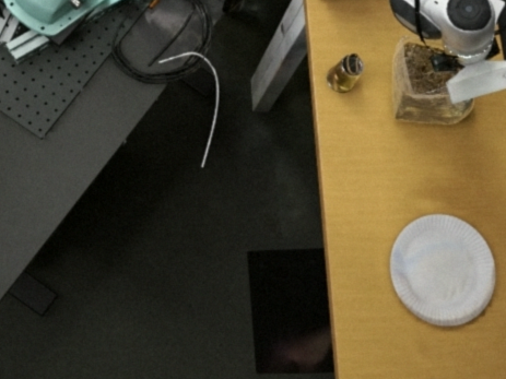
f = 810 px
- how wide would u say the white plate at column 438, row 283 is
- 0.23 m
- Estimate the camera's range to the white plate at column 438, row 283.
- 1.68 m
